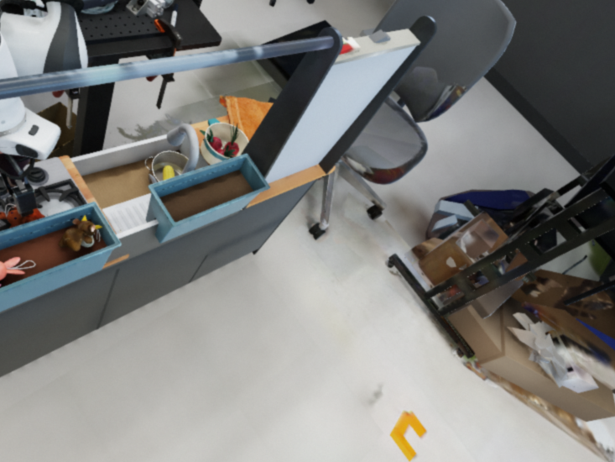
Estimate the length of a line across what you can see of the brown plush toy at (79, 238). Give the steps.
Physical size ≈ 6.0 cm
Edges: (72, 250), (91, 222)
Apparent size = √((91 − 72)² + (250 − 222)²) = 34 px
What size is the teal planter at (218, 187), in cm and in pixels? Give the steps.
Physical size ≈ 27.5 cm
Edges: (146, 218), (259, 170)
Apparent size = √((259 − 146)² + (218 − 170)²) = 123 px
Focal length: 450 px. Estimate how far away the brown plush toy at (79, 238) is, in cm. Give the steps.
Distance = focal length × physical size ÷ apparent size = 450 × 6.0 ÷ 34 = 79.4 cm
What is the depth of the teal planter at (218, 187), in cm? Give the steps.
Distance = focal length × physical size ÷ apparent size = 450 × 27.5 ÷ 123 = 100.6 cm
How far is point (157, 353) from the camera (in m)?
1.475
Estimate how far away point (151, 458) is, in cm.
131.3
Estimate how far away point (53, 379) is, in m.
1.316
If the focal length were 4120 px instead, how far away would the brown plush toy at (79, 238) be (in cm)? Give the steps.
Distance = focal length × physical size ÷ apparent size = 4120 × 6.0 ÷ 34 = 727.1 cm
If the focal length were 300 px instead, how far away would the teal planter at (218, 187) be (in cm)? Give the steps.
Distance = focal length × physical size ÷ apparent size = 300 × 27.5 ÷ 123 = 67.1 cm
